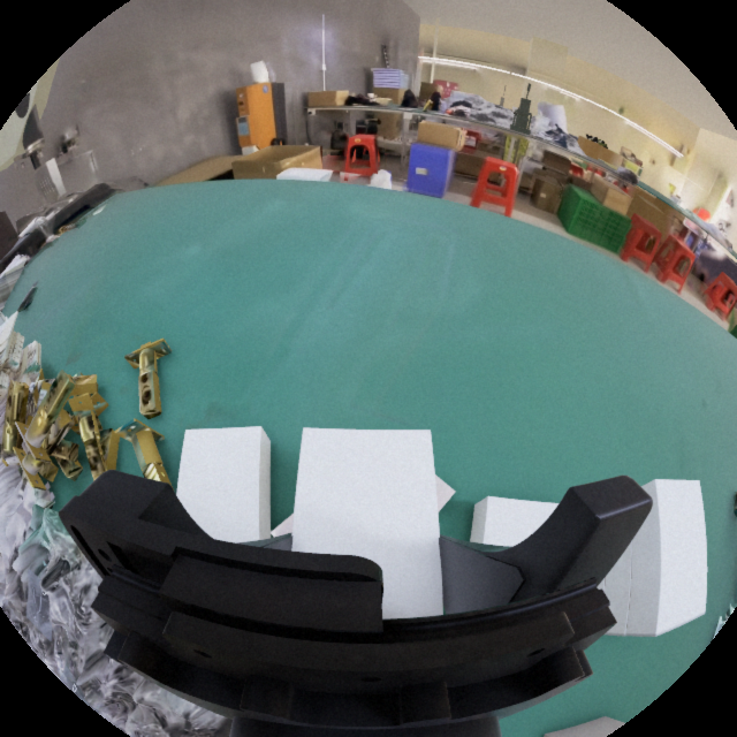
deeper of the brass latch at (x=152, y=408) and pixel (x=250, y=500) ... brass latch at (x=152, y=408)
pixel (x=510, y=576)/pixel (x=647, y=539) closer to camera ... pixel (x=510, y=576)
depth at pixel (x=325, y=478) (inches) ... 6
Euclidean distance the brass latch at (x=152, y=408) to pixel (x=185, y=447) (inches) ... 3
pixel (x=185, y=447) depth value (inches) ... 8
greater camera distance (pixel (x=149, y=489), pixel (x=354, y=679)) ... pixel (x=149, y=489)
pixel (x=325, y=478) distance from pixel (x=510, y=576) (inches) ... 4
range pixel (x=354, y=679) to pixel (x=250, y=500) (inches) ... 8
